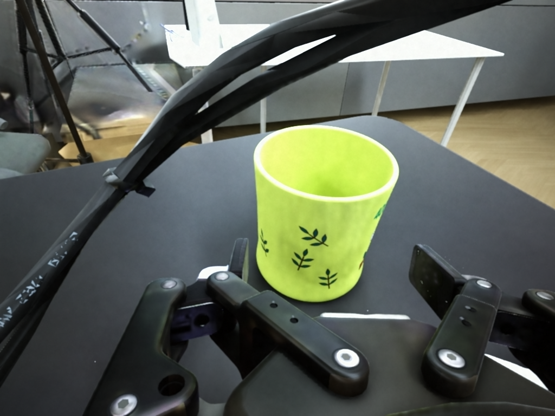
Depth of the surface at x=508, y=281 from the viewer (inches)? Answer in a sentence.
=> Looking through the camera, the surface at x=508, y=281 is about 9 inches away.
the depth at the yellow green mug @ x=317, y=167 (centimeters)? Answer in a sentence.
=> Relative to the camera, the yellow green mug @ x=317, y=167 sits at a depth of 24 centimeters.
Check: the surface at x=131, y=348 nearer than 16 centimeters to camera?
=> Yes
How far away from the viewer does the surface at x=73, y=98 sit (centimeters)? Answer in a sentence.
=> Looking through the camera, the surface at x=73, y=98 is about 112 centimeters away.
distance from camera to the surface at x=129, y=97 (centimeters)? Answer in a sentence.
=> The distance from the camera to the surface at x=129, y=97 is 116 centimeters.
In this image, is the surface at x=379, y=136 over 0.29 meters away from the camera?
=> Yes
